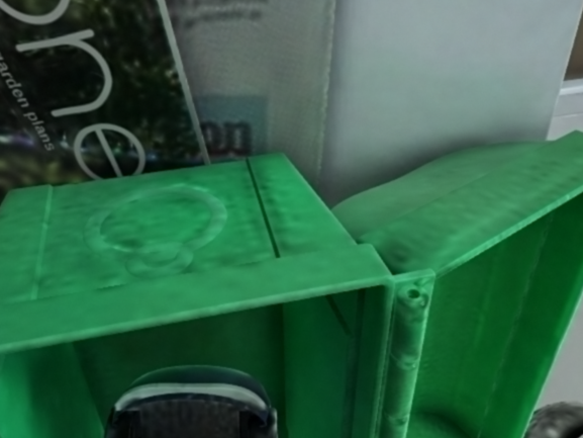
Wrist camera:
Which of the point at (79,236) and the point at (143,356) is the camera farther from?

the point at (143,356)

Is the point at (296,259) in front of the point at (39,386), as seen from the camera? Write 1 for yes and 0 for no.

1

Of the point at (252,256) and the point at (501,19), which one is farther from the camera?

the point at (501,19)

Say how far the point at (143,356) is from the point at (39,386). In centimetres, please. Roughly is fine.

4 cm

